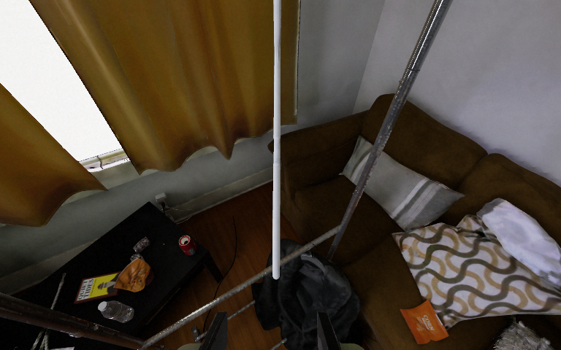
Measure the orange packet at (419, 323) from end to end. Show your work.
Actual size ≈ 12.7 cm
Edges: (410, 329), (437, 315)
Size in the image = √((437 - 410)² + (329 - 315)²) = 30 px
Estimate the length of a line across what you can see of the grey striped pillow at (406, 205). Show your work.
Actual size ≈ 30.6 cm
Edges: (397, 223), (423, 175)
Size in the image = √((423 - 397)² + (223 - 175)²) = 55 px
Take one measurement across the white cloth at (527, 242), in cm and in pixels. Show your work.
Actual size ≈ 16.1 cm
Edges: (512, 256), (543, 228)
Size in the image = √((543 - 512)² + (256 - 228)²) = 42 px
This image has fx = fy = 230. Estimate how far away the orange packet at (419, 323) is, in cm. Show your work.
Distance = focal length × actual size / size in the image = 230 × 12.7 / 30 = 97.4 cm
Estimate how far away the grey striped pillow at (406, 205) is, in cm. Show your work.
Distance = focal length × actual size / size in the image = 230 × 30.6 / 55 = 128.0 cm
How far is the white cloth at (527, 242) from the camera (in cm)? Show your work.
Distance = focal length × actual size / size in the image = 230 × 16.1 / 42 = 88.2 cm
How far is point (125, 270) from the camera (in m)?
1.04
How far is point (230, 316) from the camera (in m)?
1.29
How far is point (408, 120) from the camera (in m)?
1.34
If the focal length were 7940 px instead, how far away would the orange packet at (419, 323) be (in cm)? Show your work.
Distance = focal length × actual size / size in the image = 7940 × 12.7 / 30 = 3361.3 cm
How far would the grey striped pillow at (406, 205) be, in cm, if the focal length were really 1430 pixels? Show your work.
Distance = focal length × actual size / size in the image = 1430 × 30.6 / 55 = 795.6 cm
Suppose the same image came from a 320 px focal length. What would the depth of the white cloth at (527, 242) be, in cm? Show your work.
Distance = focal length × actual size / size in the image = 320 × 16.1 / 42 = 122.7 cm
